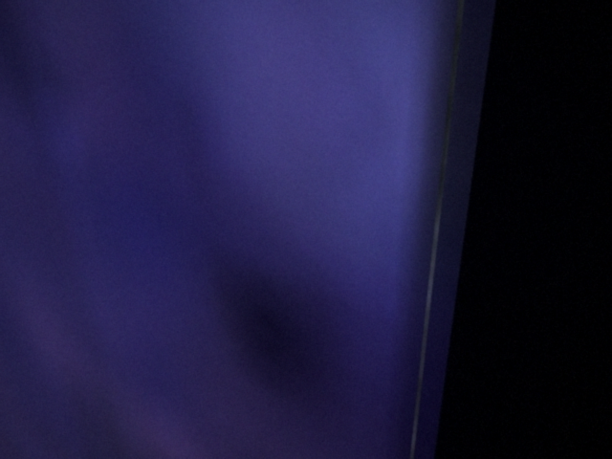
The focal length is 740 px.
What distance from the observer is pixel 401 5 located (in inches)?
12.37

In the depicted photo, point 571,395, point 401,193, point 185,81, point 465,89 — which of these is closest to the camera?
point 571,395

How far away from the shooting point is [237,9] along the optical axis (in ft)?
1.222

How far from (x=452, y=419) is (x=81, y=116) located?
12.74 inches

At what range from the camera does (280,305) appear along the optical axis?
0.472 meters

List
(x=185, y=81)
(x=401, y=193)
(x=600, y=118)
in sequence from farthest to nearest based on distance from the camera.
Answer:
1. (x=185, y=81)
2. (x=401, y=193)
3. (x=600, y=118)

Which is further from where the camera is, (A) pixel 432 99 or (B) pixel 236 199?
(B) pixel 236 199

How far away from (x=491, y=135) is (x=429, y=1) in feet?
0.259

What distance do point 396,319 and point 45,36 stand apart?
0.972ft

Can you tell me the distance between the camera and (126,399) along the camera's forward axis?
0.695 m

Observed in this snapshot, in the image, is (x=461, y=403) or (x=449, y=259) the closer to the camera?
(x=461, y=403)

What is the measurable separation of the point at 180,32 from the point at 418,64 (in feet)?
0.491

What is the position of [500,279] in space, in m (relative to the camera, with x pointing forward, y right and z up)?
(0.286, 0.076, -0.020)

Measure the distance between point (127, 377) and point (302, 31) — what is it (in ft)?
1.387

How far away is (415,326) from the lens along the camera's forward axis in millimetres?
405

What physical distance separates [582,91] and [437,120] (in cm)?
10.5

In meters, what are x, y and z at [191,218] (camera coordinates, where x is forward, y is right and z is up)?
(0.486, -0.076, 0.007)

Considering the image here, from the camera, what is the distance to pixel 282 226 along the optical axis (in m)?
0.433

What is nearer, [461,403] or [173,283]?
[461,403]

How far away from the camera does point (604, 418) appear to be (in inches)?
11.34

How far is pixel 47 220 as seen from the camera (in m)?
0.617

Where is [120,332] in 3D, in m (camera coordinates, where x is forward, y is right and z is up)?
(0.634, -0.159, -0.089)

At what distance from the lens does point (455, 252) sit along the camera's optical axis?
0.362 metres
